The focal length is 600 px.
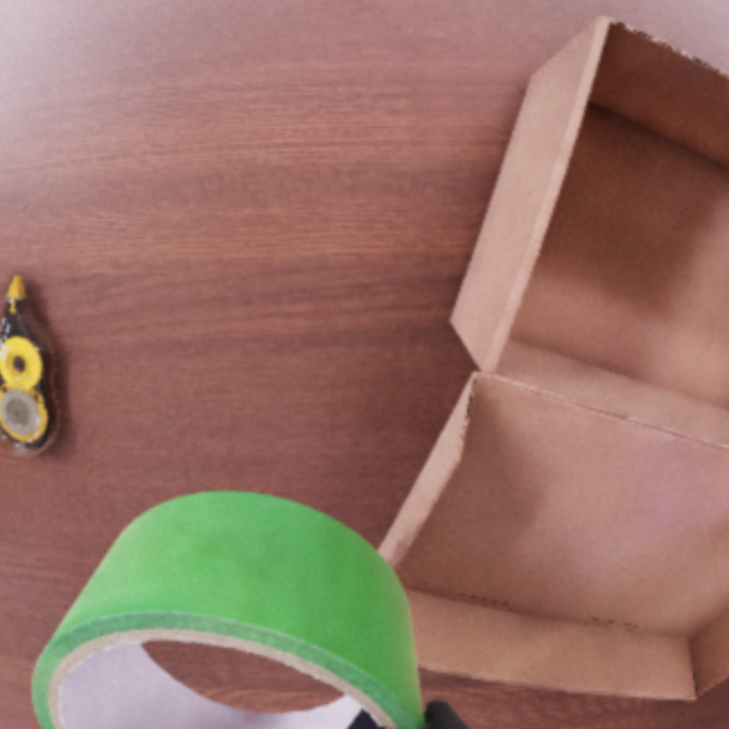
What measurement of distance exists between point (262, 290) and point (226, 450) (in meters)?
0.088

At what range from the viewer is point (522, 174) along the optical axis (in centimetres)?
22.3

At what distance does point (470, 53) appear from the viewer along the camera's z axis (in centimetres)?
26.2

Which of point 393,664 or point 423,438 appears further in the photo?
point 423,438

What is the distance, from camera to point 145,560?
0.118 m

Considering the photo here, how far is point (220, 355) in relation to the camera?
0.302 m

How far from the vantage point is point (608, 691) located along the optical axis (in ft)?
0.838

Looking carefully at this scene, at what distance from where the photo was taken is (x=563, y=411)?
20.3 cm

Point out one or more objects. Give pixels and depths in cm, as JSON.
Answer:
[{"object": "brown cardboard container", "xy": [594, 517], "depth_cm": 23.3}, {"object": "green tape roll", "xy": [91, 703], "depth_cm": 12.6}]

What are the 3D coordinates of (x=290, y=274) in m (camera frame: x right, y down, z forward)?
(-0.037, -0.044, 0.291)

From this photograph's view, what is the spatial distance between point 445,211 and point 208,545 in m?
0.208

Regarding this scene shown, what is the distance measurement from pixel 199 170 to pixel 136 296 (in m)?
0.073

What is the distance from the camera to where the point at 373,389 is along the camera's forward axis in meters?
0.304

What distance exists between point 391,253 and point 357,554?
0.178 metres

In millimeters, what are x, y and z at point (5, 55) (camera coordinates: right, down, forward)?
(-205, -166, 264)

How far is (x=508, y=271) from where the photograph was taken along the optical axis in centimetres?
20.2

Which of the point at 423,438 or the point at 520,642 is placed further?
the point at 423,438
